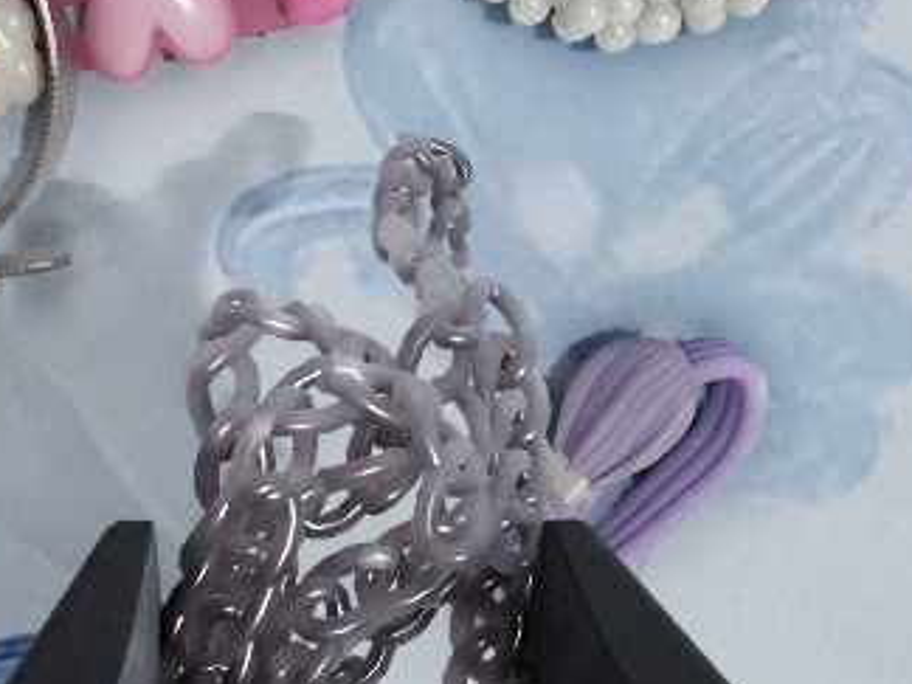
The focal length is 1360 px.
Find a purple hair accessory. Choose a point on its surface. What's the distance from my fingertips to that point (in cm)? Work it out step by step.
Where the fingertips would meet: pixel (345, 574), depth ≈ 10.2 cm
Purple hair accessory: pixel (634, 384), depth ≈ 20.2 cm
Ahead = object depth − fingertip depth = 20.2 − 10.2 = 10.0 cm
Right of the fingertips ≈ 4.8 cm
Down from the fingertips ≈ -1.4 cm
Total distance = √(ahead² + right² + down²) = √(10.0² + 4.8² + (-1.4)²) = 11.2 cm
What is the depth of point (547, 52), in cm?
19.8
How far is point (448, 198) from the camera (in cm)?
14.4
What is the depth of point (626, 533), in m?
0.221
